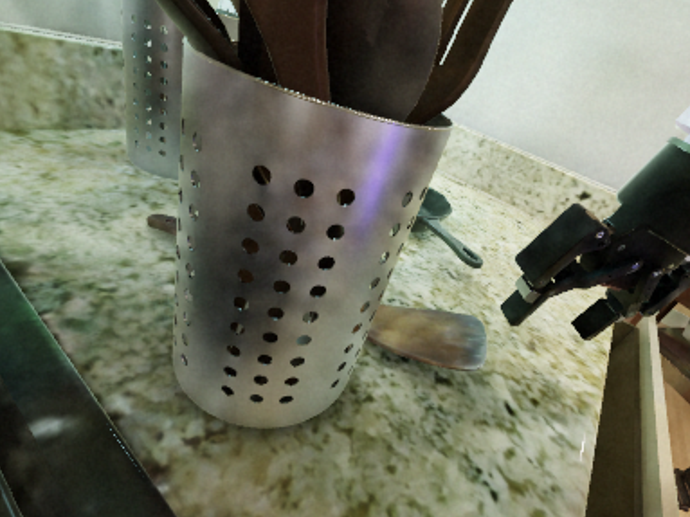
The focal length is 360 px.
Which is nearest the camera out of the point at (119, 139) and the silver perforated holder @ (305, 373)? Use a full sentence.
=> Out of the point at (119, 139) and the silver perforated holder @ (305, 373), closest to the camera is the silver perforated holder @ (305, 373).
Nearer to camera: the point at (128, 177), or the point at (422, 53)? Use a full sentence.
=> Comparing the point at (128, 177) and the point at (422, 53), the smaller distance from the camera belongs to the point at (422, 53).
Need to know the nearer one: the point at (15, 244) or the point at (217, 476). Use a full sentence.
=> The nearer to the camera, of the point at (15, 244) and the point at (217, 476), is the point at (217, 476).
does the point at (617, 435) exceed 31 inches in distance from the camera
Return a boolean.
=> false
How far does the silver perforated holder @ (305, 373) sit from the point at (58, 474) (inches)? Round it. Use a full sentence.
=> The segment joining the point at (58, 474) and the silver perforated holder @ (305, 373) has a length of 4 inches.
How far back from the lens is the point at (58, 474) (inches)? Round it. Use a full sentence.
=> From where the picture was taken, the point at (58, 474) is about 6 inches away.
